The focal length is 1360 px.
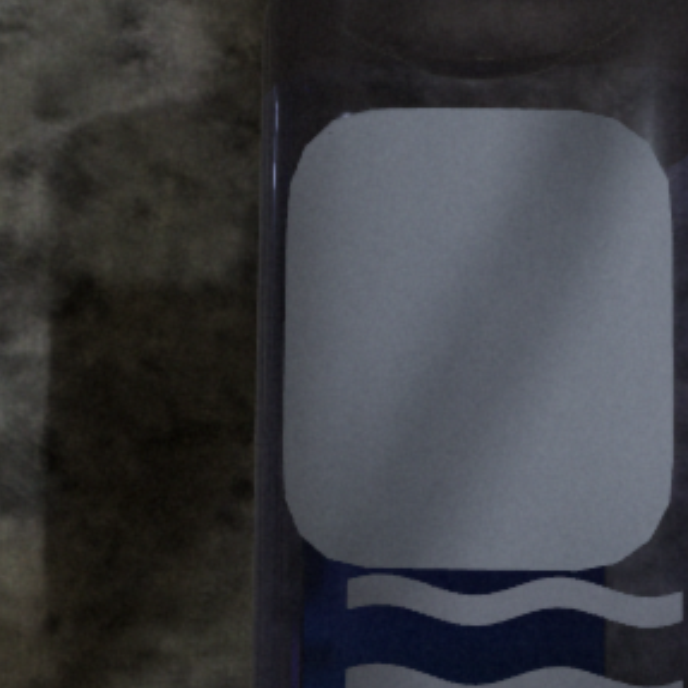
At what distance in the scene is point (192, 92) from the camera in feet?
0.732

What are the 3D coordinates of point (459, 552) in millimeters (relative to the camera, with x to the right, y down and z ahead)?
(13, 24, 153)

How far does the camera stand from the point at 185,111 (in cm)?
22.3

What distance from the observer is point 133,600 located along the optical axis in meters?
0.213

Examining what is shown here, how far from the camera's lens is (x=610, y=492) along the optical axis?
155 millimetres

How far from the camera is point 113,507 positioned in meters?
0.215

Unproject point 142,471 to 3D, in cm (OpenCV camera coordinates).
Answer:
(-3.2, 2.0, 21.6)

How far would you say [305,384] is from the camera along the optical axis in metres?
0.159

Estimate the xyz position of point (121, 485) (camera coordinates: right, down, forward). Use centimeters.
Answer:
(-3.6, 2.3, 21.5)

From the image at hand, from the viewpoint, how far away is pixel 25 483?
0.215 metres

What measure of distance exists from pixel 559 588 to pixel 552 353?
2.7cm

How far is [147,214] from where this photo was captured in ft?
0.724

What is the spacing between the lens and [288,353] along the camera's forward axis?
162 mm
